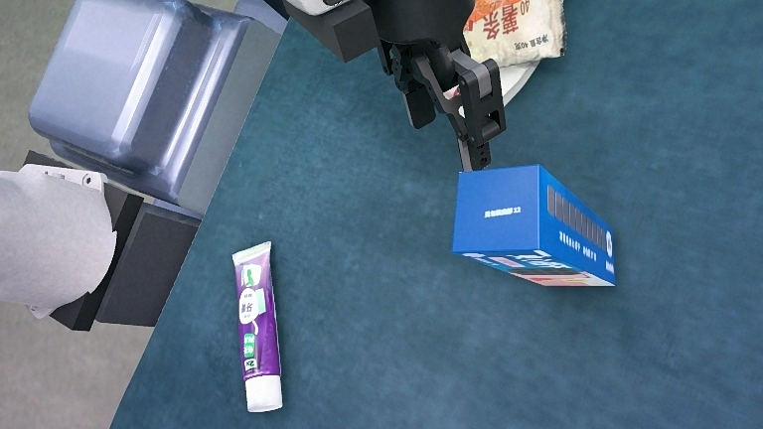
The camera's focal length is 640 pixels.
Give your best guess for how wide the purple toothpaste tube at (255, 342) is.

About 3.9 cm.

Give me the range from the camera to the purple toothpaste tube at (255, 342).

About 62.0 cm.

